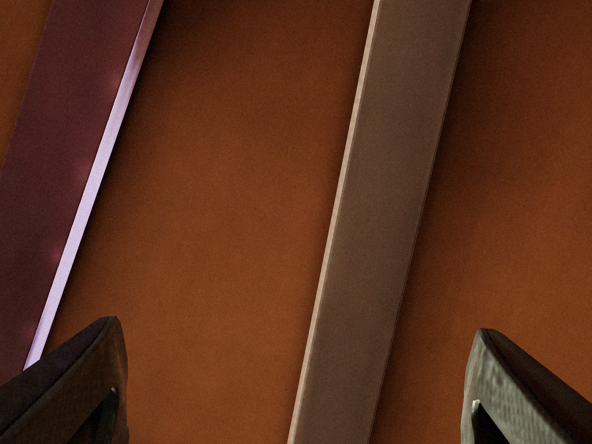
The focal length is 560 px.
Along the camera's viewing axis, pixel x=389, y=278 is 17.1 cm out.
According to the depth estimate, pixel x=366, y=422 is 18.2 cm from the camera.
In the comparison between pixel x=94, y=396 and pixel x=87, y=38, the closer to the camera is pixel x=94, y=396.
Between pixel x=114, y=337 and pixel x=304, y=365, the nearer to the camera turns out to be pixel x=114, y=337.
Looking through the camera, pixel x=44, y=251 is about 17.0 cm away.
